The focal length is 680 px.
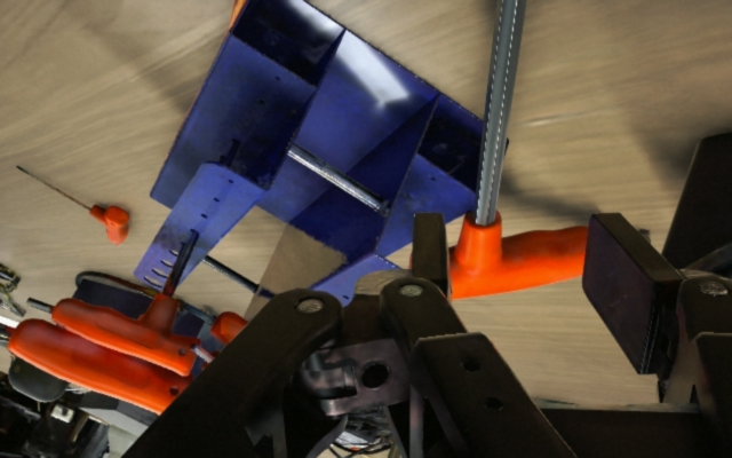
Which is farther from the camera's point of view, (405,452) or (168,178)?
(168,178)

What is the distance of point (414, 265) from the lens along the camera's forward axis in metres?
0.140

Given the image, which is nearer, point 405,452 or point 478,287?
point 405,452

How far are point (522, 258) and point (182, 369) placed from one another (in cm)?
15.2

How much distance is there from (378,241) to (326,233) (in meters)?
0.085

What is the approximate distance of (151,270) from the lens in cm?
37.3

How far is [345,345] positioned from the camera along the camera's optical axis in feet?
0.394

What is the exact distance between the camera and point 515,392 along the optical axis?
0.092 metres

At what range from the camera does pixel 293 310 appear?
0.393 feet

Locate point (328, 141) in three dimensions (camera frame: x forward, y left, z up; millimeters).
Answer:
(347, 19, 45)

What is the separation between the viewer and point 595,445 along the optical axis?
0.092 metres

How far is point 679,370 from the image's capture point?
0.116m

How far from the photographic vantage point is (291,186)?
15.85 inches

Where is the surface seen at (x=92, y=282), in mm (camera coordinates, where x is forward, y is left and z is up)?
(759, 306, -59)

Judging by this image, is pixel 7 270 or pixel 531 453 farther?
pixel 7 270

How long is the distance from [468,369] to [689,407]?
0.033m

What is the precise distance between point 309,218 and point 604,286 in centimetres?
25.3
